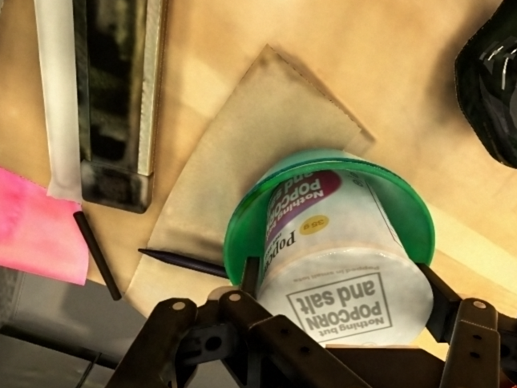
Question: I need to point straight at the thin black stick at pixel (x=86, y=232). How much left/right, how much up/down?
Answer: 16.6 cm to the left, 0.0 cm up

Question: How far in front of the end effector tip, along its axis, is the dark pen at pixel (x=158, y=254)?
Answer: 6.5 cm

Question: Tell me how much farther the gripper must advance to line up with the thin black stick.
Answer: 6.2 cm

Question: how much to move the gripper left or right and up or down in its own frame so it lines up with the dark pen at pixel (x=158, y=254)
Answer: 11.9 cm to the left, 1.9 cm down

